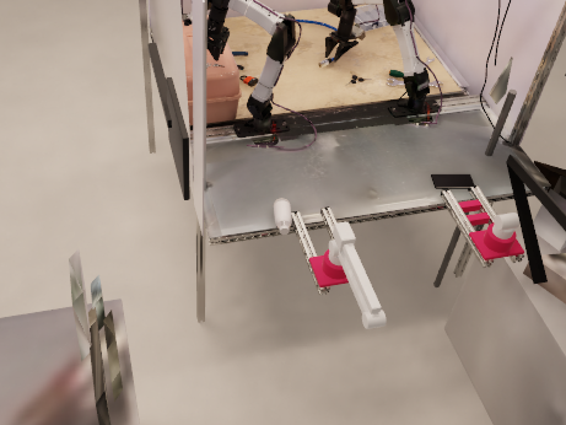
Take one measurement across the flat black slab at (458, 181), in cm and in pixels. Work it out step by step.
Physical size ≈ 13.9 cm
Endpoints: (433, 181), (473, 181)
Size in the image = 473 - 433 = 40 px
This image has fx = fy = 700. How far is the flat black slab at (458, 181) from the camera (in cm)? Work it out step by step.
Depth = focal length × physical size / size in the image = 700 × 13.9 / 40 = 243.2 cm
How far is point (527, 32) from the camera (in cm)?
244.6
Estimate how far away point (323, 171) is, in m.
2.44
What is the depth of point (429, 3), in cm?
308.8
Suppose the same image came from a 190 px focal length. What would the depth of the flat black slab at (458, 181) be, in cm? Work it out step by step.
Depth = focal length × physical size / size in the image = 190 × 13.9 / 40 = 66.0 cm
